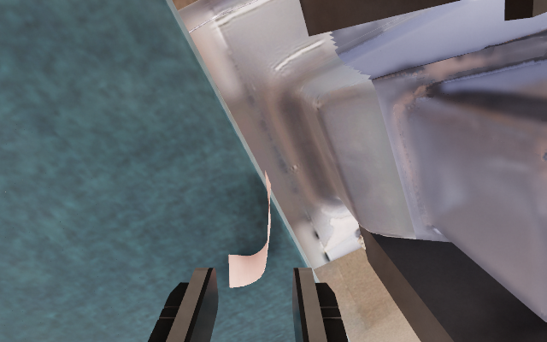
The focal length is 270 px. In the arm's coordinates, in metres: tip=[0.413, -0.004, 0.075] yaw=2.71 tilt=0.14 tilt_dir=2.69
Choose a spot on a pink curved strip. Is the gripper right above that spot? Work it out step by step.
Pink curved strip: at (238, 265)
Where the gripper would land: (246, 212)
Error right in the image ≈ -0.006 m
Error up in the image ≈ -0.032 m
Image right, in the arm's axes = (cos(yaw), sin(yaw)) = (cos(2.71), sin(2.71)) = (-0.908, 0.418)
Image up, in the arm's axes = (-sin(yaw), cos(yaw)) = (-0.418, -0.908)
Move = error right · image right + error up · image up = -0.006 · (-0.908, 0.418) + (-0.032) · (-0.418, -0.908) = (0.019, 0.027) m
Target = tip + move = (0.413, -0.004) + (0.019, 0.027) = (0.432, 0.023) m
Distance to move = √(0.019² + 0.027²) = 0.033 m
Lined up (within 0.02 m)? 0.033 ≥ 0.02, so no
